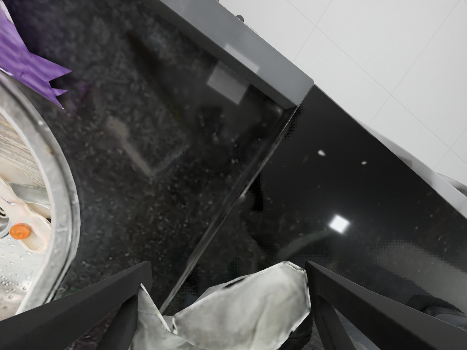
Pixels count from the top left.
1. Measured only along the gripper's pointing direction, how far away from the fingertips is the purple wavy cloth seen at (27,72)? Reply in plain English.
Measured along the approach axis, the fingertips are short of the purple wavy cloth seen at (27,72) by 0.033 m.
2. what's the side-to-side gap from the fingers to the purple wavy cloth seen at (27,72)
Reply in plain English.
The arm's lateral step to align the jaws with the purple wavy cloth seen at (27,72) is 0.116 m to the left.
